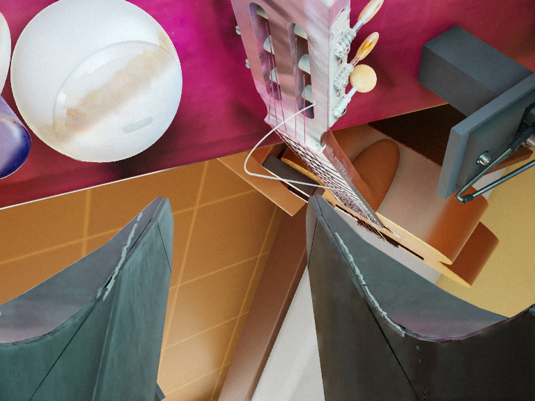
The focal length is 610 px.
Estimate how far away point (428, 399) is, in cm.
6.1
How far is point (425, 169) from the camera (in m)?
0.764
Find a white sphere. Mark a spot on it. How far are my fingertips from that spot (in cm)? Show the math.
Where the fingertips would meet: at (237, 190), depth ≈ 14.7 cm
White sphere: at (60, 66), depth ≈ 33.5 cm
Forward = object depth − fingertip depth = 33.5 − 14.7 = 18.8 cm
Right of the fingertips ≈ -10.7 cm
Down from the fingertips ≈ -7.2 cm
Total distance = √(forward² + right² + down²) = √(18.8² + (-10.7)² + (-7.2)²) = 22.8 cm
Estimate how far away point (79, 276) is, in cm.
9.8
